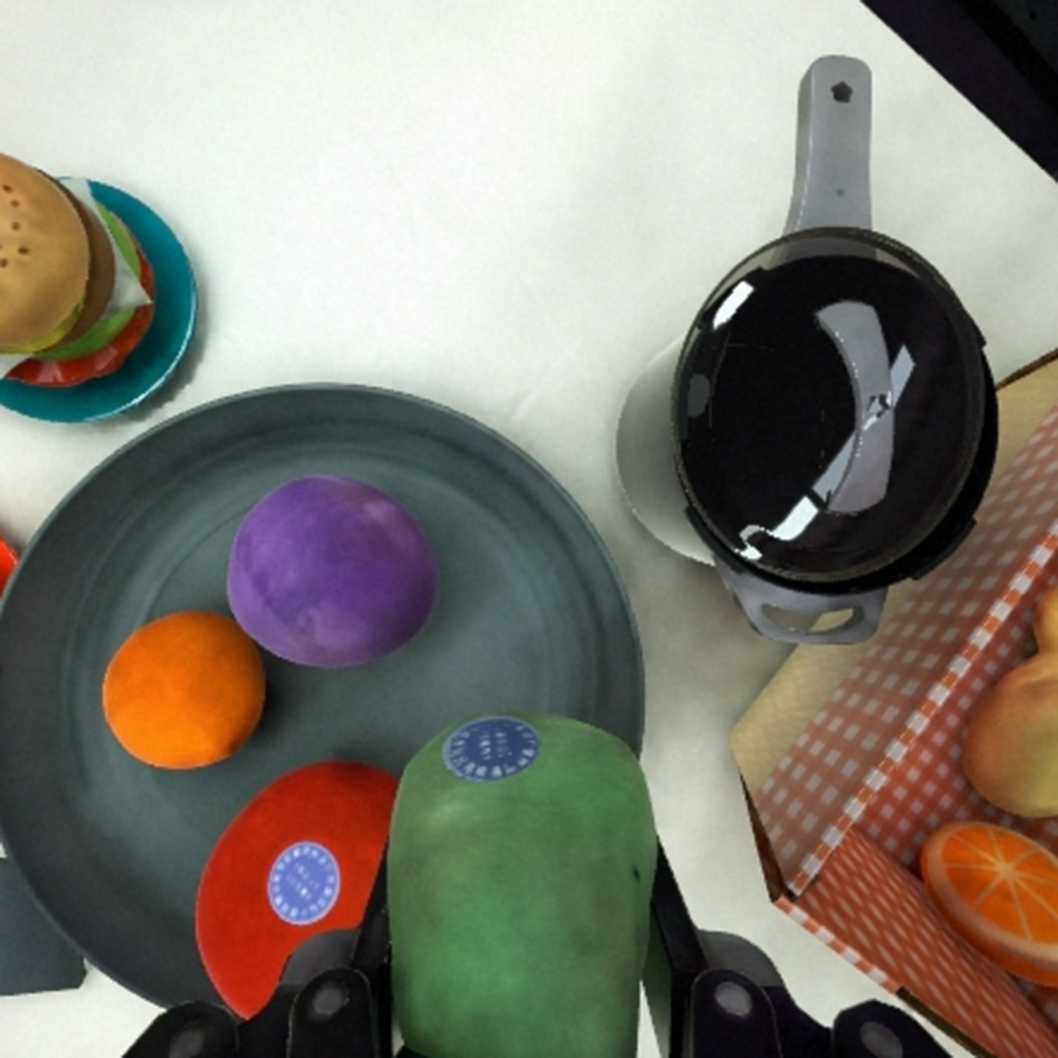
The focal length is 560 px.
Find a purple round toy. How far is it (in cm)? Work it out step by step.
Position in the image: (299, 581)
Opposite edges: (229, 570), (436, 570)
Span in pixels = 436 - 229 = 207 px
True span: about 6.5 cm
Distance from the camera = focal length * true span / span in pixels = 560 * 6.5 / 207 = 17.6 cm
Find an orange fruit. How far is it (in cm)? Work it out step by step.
Position in the image: (180, 662)
Opposite edges: (183, 611), (183, 769)
Span in pixels = 769 - 611 = 158 px
True span: about 5.5 cm
Distance from the camera = focal length * true span / span in pixels = 560 * 5.5 / 158 = 19.5 cm
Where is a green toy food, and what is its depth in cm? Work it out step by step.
Position in the image: (514, 817)
Opposite edges: (389, 911), (649, 911)
Span in pixels = 649 - 389 = 260 px
True span: about 4.5 cm
Distance from the camera = focal length * true span / span in pixels = 560 * 4.5 / 260 = 9.7 cm
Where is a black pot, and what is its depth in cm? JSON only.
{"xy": [638, 457], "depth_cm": 21.5}
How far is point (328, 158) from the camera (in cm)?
24.8
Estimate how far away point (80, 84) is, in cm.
23.9
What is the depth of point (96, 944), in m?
0.21
